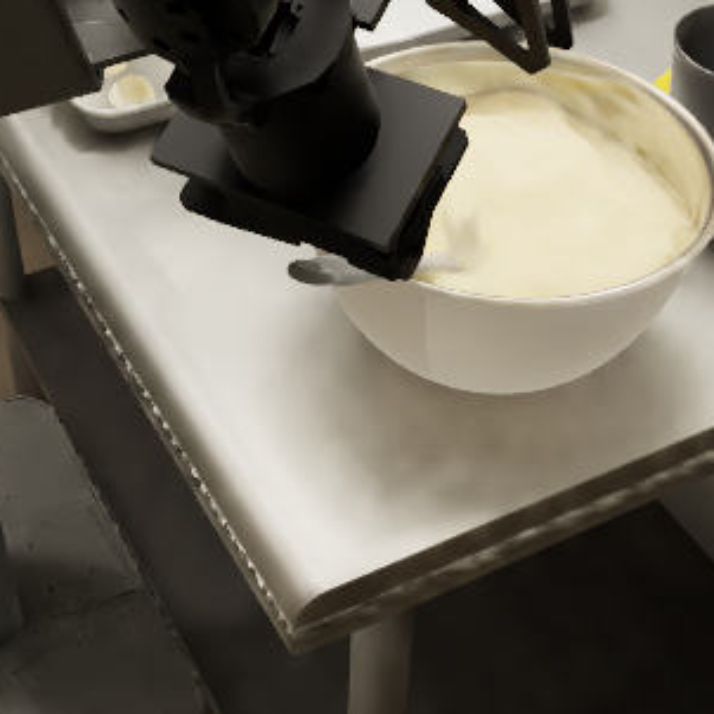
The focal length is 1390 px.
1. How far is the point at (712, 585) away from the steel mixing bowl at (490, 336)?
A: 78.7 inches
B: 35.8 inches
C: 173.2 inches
B
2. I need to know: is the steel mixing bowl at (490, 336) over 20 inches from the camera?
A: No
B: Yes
B
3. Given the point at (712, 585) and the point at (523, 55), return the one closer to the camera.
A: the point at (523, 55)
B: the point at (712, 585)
A
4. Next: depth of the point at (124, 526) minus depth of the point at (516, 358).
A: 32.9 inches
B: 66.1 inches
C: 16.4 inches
A
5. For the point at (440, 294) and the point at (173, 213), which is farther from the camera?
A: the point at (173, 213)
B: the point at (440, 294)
A
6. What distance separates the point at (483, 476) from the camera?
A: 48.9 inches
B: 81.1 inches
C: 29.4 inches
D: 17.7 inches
C
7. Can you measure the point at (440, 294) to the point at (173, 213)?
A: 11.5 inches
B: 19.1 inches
A
